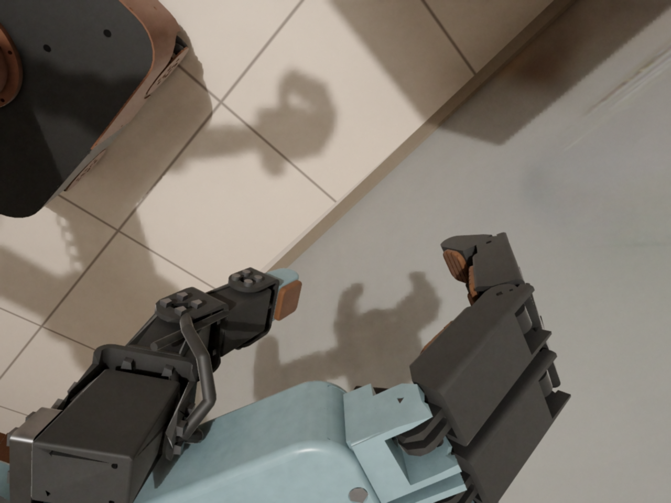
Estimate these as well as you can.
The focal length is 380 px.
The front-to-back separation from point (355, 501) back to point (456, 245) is 3.3 inches.
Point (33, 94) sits 27.2 inches from the camera.
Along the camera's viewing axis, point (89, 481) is 3.5 inches out.
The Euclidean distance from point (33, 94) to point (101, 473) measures 33.5 inches.
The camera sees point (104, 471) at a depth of 3.5 inches.
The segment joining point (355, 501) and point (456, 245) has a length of 4.8 inches.
